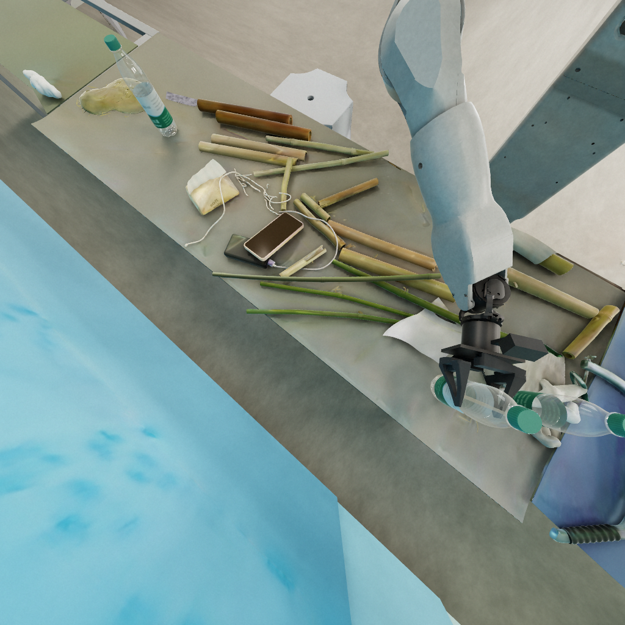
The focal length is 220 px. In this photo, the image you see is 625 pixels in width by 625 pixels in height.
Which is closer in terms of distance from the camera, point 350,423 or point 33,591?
point 33,591

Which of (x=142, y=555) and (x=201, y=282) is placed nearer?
(x=142, y=555)

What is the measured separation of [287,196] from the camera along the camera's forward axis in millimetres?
668

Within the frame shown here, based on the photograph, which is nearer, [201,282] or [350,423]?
[350,423]

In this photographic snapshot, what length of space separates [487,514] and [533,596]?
1.181 ft

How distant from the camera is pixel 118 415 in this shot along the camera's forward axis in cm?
64.0

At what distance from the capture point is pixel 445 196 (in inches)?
14.34

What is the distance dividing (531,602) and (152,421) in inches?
74.89

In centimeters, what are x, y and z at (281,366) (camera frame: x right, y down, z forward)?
(-19.6, 33.6, 134.0)

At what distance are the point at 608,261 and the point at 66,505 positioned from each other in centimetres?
268.8

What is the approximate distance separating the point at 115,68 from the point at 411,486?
2329 millimetres

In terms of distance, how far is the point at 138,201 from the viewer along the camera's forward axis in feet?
2.24

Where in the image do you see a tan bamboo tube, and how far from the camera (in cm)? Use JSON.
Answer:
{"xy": [413, 256], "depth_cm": 58.7}

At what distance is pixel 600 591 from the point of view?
1.03 meters

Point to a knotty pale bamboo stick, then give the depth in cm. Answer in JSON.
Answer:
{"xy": [303, 142], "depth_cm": 69.6}

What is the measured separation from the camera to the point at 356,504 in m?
1.15

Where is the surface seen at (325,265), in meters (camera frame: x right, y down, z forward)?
(0.037, -0.134, 0.608)

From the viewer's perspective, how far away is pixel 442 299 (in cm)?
56.9

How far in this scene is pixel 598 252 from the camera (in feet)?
4.67

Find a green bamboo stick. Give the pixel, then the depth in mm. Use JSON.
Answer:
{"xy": [320, 292], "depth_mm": 576}

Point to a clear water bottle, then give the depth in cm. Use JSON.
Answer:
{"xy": [493, 414], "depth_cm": 30.9}
